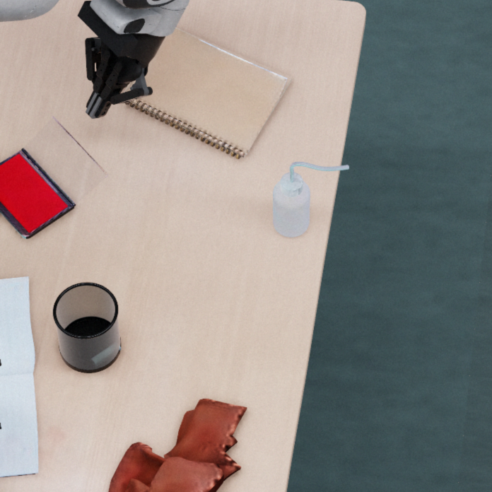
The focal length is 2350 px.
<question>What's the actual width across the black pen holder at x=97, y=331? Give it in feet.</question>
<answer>approx. 0.3 ft</answer>
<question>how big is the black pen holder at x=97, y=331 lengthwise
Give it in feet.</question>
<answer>approx. 0.4 ft</answer>
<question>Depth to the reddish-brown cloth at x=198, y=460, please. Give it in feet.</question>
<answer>approx. 10.1 ft</answer>
